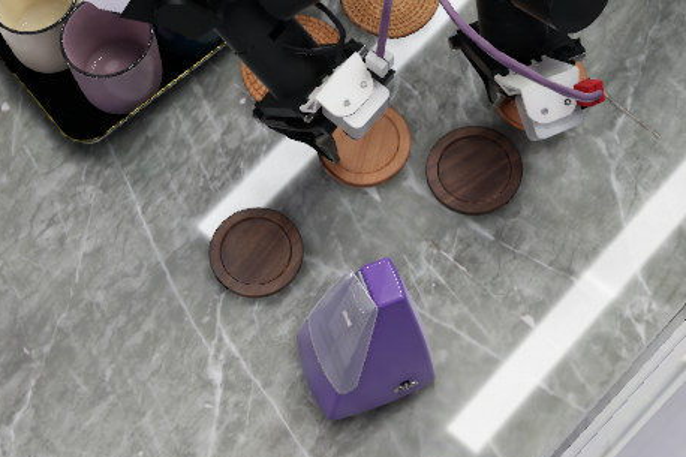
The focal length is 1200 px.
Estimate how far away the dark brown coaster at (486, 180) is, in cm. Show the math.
Real size ≈ 9.1 cm
Opposite edges: (425, 170), (522, 170)
Size in the image = 522 − 425 = 97 px
Distance = focal length × real size ÷ size in the image = 1200 × 9.1 ÷ 97 = 112.6 cm
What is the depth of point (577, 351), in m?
1.089
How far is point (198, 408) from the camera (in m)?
1.118
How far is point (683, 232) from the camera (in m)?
1.107
